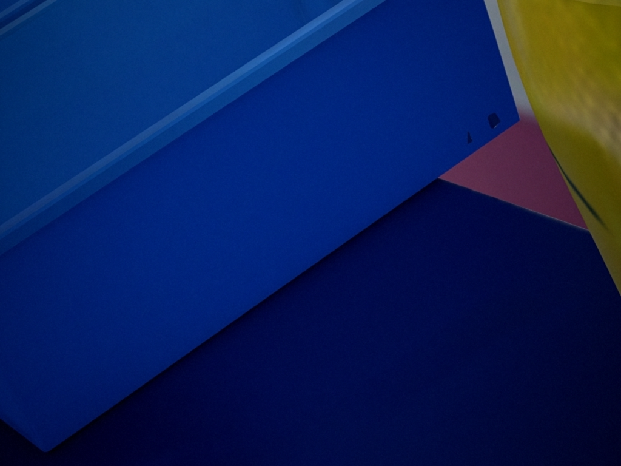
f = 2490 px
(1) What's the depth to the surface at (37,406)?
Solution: 49.4 cm
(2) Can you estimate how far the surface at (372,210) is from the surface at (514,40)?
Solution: 31.9 cm
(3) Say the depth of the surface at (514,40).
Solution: 20.8 cm
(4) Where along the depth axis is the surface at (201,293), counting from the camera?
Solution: 50.8 cm
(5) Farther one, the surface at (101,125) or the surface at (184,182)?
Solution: The surface at (101,125)
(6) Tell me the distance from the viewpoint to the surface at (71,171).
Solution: 58.1 cm
